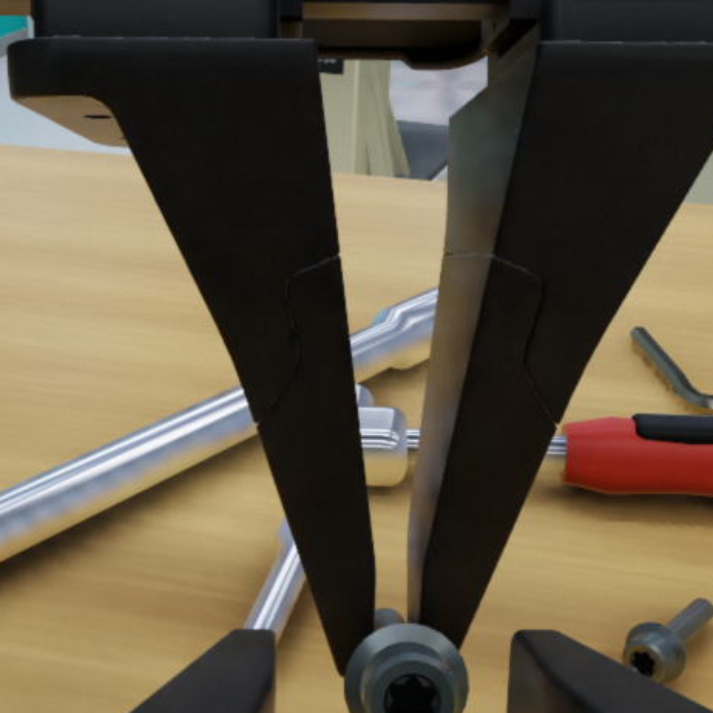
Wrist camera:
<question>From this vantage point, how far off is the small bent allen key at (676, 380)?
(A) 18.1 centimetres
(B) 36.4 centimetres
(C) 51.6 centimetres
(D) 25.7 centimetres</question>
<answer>(B)</answer>
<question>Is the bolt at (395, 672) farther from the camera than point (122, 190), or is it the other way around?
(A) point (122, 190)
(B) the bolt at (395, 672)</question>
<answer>(A)</answer>
